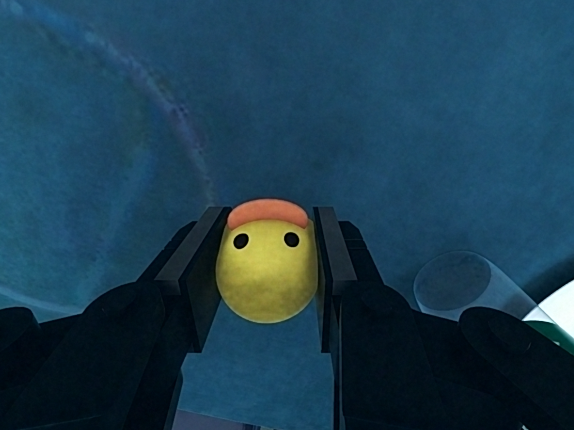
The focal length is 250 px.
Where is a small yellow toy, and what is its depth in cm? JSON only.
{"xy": [253, 253], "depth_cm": 6.0}
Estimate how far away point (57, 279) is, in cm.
19.2
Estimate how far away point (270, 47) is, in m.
0.14
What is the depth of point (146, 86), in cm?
14.2
